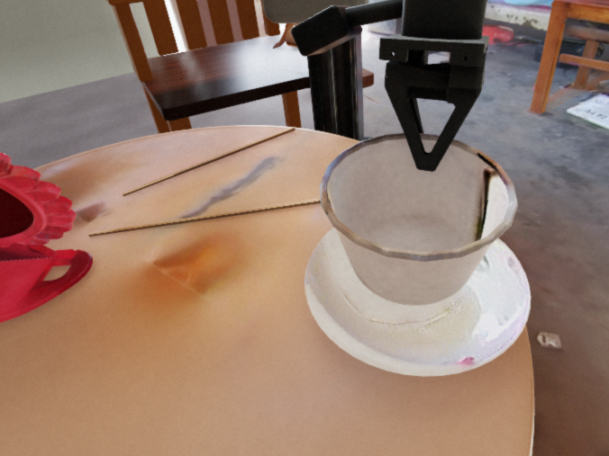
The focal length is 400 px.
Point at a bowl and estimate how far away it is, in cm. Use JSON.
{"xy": [413, 240], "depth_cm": 32.9}
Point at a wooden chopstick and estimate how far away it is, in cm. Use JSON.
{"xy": [110, 231], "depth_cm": 41.8}
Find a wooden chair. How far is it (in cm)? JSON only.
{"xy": [583, 15], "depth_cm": 149.9}
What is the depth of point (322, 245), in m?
0.346
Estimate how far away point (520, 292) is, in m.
0.298
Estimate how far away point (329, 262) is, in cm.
34.1
